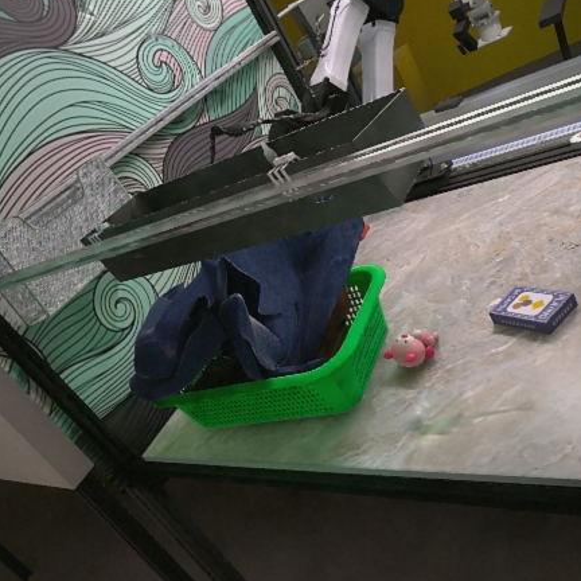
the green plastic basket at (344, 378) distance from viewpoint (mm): 843
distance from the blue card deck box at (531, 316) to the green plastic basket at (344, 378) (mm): 249
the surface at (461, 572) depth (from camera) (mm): 1451
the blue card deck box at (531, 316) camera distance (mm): 811
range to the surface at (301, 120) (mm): 1204
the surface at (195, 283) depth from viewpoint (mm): 958
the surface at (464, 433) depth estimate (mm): 732
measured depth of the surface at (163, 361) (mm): 890
